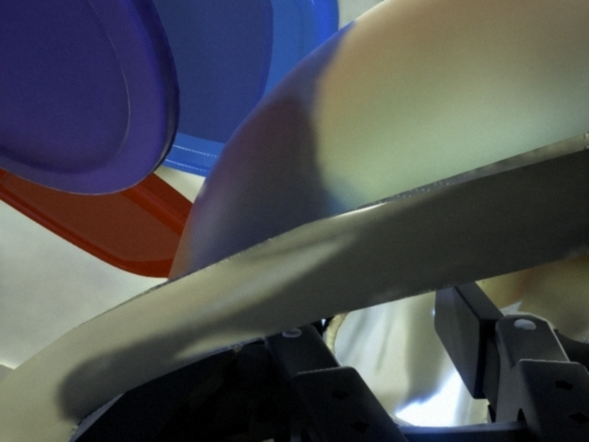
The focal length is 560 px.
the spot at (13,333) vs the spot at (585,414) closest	spot at (585,414)
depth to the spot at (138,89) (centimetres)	23
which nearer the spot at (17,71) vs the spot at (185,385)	spot at (185,385)
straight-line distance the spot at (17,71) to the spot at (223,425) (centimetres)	20
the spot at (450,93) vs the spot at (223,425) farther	spot at (223,425)
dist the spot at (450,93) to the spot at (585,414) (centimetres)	6
